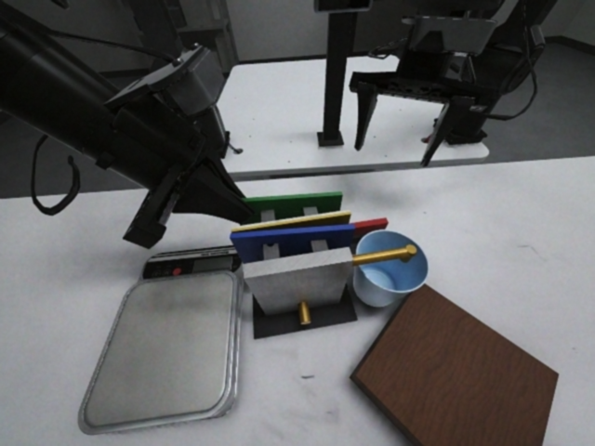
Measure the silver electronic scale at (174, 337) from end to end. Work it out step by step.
True size ≈ 19.7 cm
Opposite edges: (156, 426), (165, 252)
Apparent size = sqrt((165 - 156)^2 + (426 - 252)^2) = 174 px
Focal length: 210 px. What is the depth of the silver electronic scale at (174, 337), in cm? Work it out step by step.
Distance from the camera = focal length * true size / apparent size = 210 * 19.7 / 174 = 23.8 cm
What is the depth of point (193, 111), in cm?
14.7
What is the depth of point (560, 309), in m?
0.27
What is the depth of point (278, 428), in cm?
21.4
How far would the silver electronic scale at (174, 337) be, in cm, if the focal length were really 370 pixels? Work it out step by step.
Distance from the camera = focal length * true size / apparent size = 370 * 19.7 / 174 = 41.9 cm
